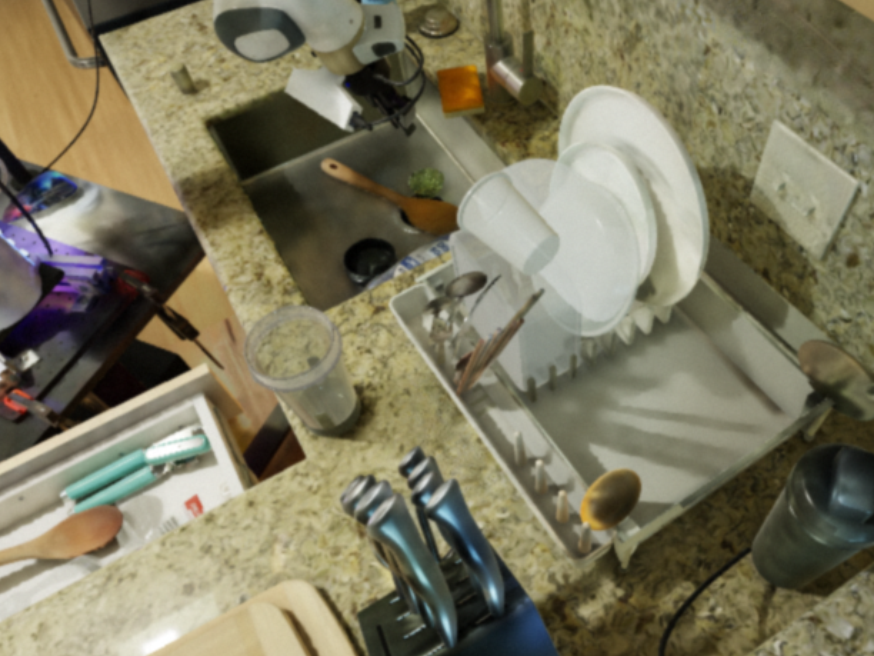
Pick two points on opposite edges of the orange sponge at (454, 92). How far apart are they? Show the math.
Real span ~ 7.2 cm
Opposite edges: (440, 95), (481, 88)
Span in pixels = sqrt((481 - 440)**2 + (95 - 88)**2) = 42 px
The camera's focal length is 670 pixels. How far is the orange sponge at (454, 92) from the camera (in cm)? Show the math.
Depth = focal length * real span / span in pixels = 670 * 7.2 / 42 = 114.9 cm
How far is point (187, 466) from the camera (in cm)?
96.2
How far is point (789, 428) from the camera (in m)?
0.714
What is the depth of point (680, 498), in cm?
75.6
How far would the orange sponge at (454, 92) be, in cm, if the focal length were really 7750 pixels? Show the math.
Depth = focal length * real span / span in pixels = 7750 * 7.2 / 42 = 1328.6 cm
